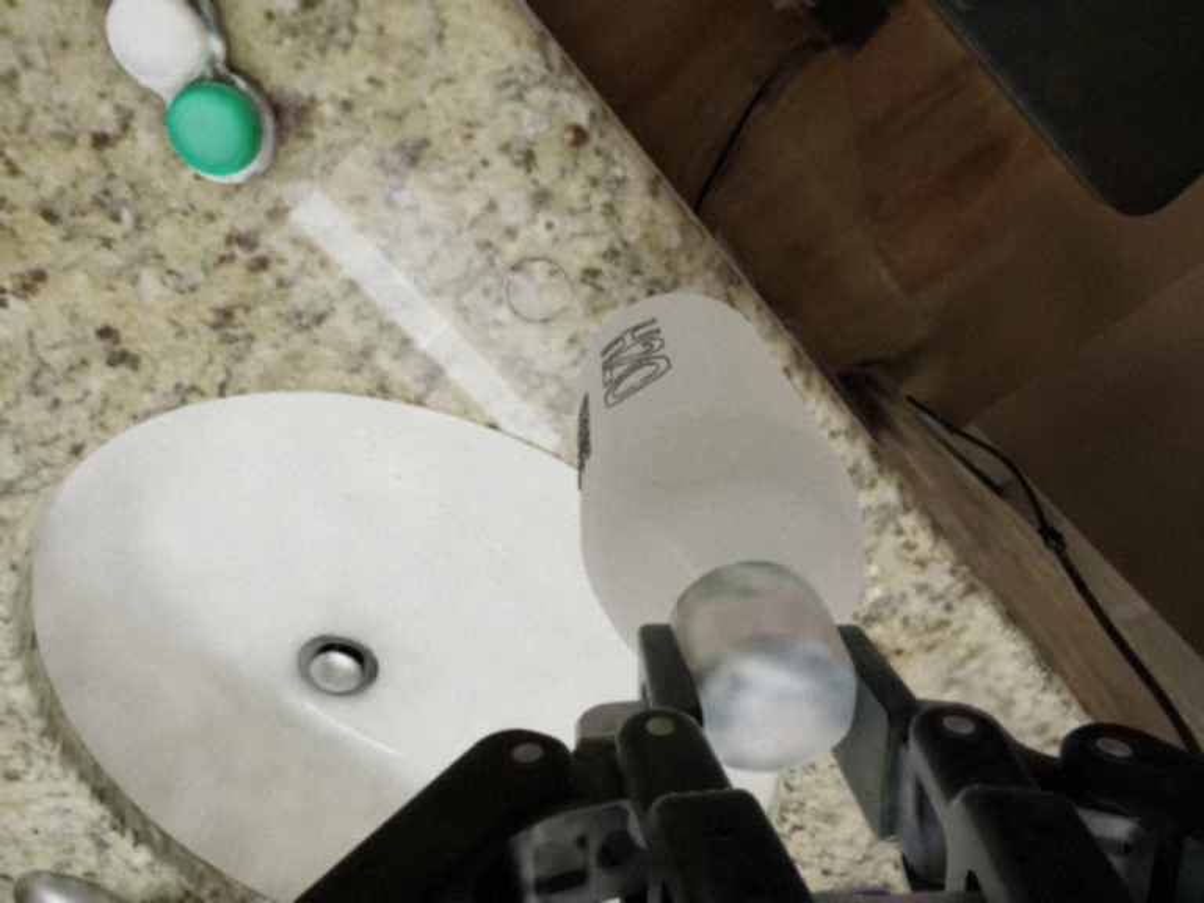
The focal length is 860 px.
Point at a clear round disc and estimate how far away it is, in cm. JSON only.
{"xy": [538, 287], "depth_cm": 33.6}
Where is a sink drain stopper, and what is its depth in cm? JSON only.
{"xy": [328, 674], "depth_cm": 60.5}
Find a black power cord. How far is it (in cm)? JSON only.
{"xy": [1193, 745], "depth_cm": 57.1}
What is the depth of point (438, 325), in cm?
34.4
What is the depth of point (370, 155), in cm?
31.5
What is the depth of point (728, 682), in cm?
14.0
